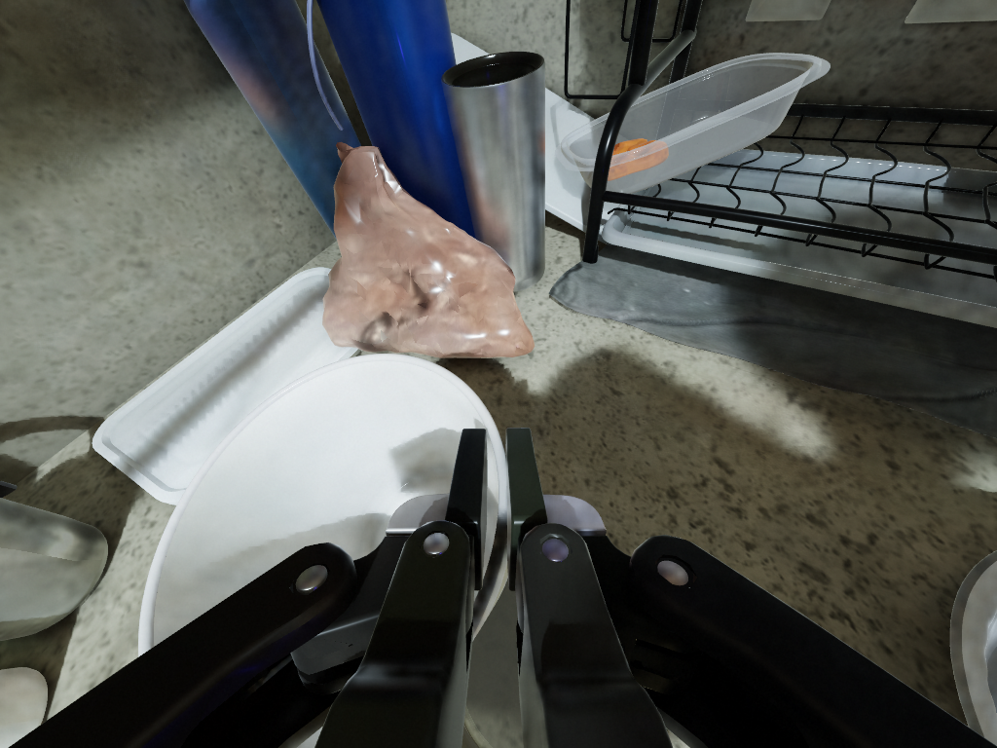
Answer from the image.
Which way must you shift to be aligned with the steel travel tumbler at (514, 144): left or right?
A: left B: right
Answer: B
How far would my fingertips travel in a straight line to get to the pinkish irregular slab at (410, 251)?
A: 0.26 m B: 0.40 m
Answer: A
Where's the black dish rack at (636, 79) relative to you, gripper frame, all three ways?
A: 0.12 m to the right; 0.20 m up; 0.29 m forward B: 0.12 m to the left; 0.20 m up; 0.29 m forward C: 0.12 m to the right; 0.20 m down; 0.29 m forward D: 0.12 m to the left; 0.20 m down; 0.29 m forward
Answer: A
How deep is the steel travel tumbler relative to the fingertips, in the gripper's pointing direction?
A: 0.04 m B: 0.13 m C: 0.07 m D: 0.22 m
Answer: D
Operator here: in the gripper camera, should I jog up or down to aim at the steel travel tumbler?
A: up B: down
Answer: A
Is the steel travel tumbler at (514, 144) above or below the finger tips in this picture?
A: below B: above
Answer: B
